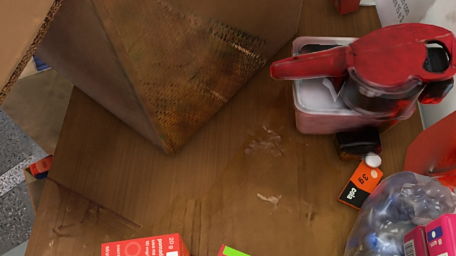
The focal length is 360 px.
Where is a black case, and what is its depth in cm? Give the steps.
Pixel: (357, 139)
Endpoints: (334, 146), (381, 143)
Size in pixels = √((381 − 334)² + (146 − 143)²) = 47 px
Actual size ≈ 6.1 cm
Depth = focal length × actual size / size in pixels = 360 × 6.1 / 47 = 46.7 cm
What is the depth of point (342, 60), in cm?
40.2
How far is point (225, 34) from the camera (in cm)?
43.0
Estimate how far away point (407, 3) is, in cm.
52.3
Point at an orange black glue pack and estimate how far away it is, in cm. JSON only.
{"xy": [357, 193], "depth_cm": 46.2}
